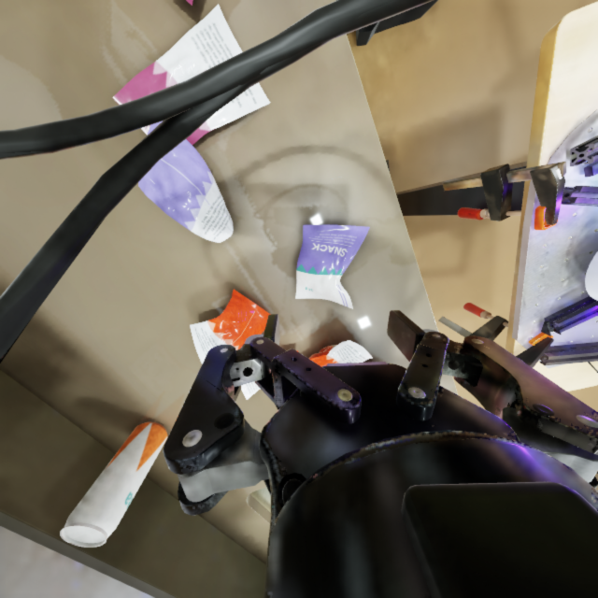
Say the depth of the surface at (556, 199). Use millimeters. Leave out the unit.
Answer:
296
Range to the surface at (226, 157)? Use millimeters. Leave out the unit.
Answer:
216
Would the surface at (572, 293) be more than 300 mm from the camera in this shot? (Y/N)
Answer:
Y
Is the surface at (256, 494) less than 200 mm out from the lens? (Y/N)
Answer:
N
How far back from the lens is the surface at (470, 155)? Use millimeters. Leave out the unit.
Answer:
1006
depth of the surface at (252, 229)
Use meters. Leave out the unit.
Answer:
0.243
